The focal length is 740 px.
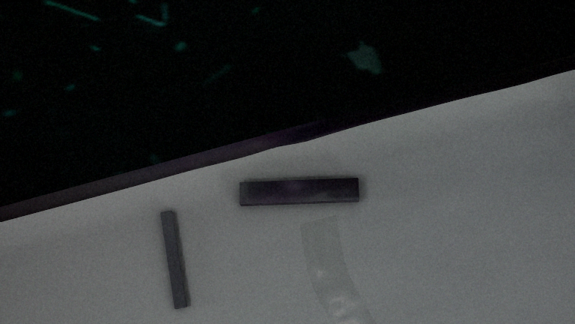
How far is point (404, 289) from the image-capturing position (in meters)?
1.703

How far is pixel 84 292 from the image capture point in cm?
175.1

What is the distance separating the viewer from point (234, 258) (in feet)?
5.740

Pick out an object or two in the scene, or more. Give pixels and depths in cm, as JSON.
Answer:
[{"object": "thin dark grey bar", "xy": [166, 217], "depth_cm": 177.2}, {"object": "long black bar", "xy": [261, 189], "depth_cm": 176.4}]

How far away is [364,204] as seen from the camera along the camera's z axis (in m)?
1.765

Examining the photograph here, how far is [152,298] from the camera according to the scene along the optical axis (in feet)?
5.696

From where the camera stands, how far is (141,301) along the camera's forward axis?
5.695 ft

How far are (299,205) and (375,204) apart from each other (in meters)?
0.182

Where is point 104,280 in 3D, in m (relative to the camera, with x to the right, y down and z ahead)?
(-0.433, 0.281, 1.755)

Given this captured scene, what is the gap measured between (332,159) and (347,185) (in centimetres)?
8.3

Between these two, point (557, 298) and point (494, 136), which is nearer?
point (557, 298)

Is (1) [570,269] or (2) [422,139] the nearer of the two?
(1) [570,269]

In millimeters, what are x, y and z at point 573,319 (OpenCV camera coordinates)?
(639, 351, 1660)

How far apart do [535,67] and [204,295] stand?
98.0cm

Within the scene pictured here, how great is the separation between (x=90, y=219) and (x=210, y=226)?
0.293 m

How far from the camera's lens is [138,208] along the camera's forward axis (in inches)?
70.73

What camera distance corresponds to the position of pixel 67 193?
1830mm
